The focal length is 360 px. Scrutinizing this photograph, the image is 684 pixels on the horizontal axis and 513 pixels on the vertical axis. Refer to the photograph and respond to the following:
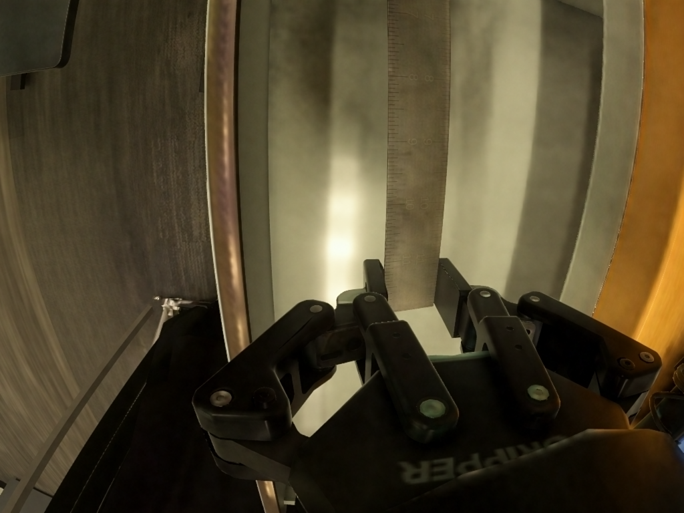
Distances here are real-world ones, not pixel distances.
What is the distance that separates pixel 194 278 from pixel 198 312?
12.1 centimetres

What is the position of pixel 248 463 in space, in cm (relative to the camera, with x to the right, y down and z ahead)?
(-2.3, 5.0, 7.4)

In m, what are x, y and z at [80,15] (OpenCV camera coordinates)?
(-0.903, -0.832, 0.789)

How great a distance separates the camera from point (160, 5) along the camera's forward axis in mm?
813

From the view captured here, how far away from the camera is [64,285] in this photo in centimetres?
120.2

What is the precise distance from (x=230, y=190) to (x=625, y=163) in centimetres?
20.6

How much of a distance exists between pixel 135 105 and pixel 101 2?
0.426 m

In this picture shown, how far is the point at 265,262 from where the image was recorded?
255mm

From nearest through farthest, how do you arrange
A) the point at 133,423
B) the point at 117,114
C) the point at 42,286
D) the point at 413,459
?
the point at 413,459
the point at 133,423
the point at 117,114
the point at 42,286

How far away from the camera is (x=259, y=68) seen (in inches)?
7.63

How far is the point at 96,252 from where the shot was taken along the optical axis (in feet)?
3.747

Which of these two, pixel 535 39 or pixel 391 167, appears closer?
pixel 391 167

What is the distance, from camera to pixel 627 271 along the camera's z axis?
13.6 centimetres

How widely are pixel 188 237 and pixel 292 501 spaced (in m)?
0.978

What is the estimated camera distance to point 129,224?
1.101 m

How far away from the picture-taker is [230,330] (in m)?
0.209

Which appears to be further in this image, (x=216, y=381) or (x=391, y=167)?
(x=391, y=167)

